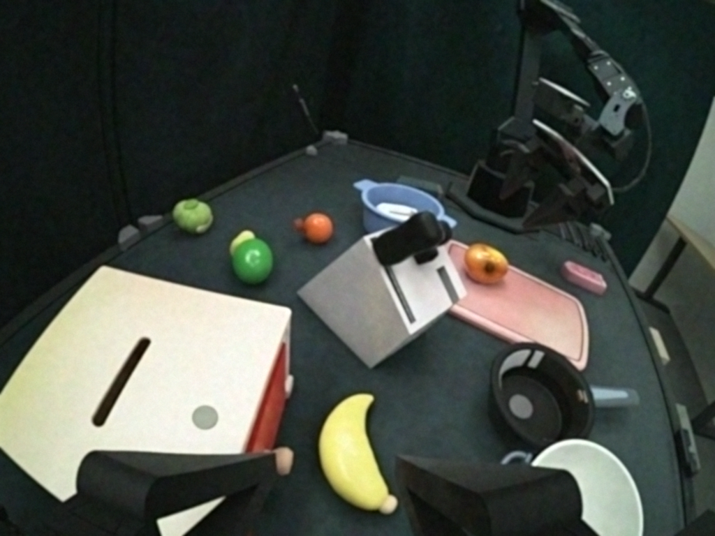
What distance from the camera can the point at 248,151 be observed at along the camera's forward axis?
23.62 inches

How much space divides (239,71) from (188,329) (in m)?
0.501

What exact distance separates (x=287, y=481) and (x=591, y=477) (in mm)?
222

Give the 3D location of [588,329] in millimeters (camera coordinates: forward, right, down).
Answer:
(356, 313, 84)

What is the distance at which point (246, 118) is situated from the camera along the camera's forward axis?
55.1 cm

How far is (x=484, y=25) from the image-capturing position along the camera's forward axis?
0.532 metres

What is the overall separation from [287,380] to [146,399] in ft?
0.391

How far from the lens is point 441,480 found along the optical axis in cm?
6.0

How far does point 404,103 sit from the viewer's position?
70.2 cm

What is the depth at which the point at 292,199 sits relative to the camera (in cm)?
48.6

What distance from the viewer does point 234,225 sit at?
1.331 feet

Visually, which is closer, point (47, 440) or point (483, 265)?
point (47, 440)

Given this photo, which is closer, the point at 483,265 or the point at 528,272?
the point at 483,265

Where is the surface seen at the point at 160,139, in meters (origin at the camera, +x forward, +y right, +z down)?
(0.392, -0.290, -0.189)

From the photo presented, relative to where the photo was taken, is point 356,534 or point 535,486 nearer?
point 535,486

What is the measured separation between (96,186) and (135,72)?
6.23 inches

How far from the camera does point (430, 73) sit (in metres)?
0.640
